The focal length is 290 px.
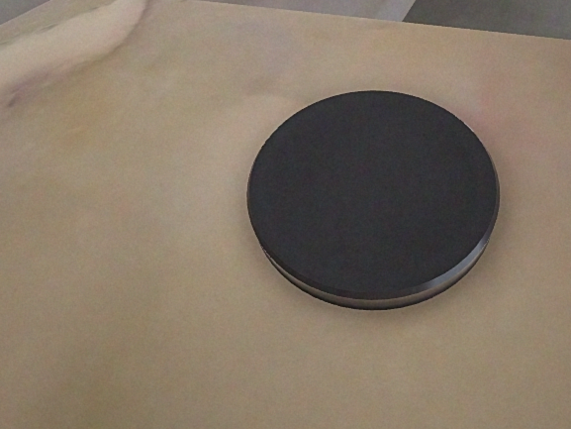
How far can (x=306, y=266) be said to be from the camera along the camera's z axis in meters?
0.073

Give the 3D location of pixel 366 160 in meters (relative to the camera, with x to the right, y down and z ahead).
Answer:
(0.024, -0.016, 0.083)

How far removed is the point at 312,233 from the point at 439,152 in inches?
1.73

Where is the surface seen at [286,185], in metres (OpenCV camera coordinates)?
(0.001, -0.009, 0.087)

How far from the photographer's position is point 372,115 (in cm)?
9.2

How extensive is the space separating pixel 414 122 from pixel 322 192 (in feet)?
0.127

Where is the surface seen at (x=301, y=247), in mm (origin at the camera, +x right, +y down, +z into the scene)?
(5, 8, 77)

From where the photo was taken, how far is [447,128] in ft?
0.267

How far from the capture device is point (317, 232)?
0.077 m

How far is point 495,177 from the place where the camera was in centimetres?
7.0

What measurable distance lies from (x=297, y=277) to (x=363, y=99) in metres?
0.064

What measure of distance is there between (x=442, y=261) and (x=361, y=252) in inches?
0.73

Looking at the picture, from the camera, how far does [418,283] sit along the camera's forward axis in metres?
0.064

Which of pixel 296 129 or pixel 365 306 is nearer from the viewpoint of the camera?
pixel 365 306

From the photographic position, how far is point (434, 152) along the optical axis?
0.259 ft

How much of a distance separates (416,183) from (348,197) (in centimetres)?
1.9

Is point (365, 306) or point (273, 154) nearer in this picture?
point (365, 306)

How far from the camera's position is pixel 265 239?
0.260ft

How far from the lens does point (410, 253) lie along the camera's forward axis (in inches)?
2.69

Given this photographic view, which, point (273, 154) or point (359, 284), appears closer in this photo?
point (359, 284)

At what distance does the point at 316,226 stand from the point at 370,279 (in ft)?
0.064
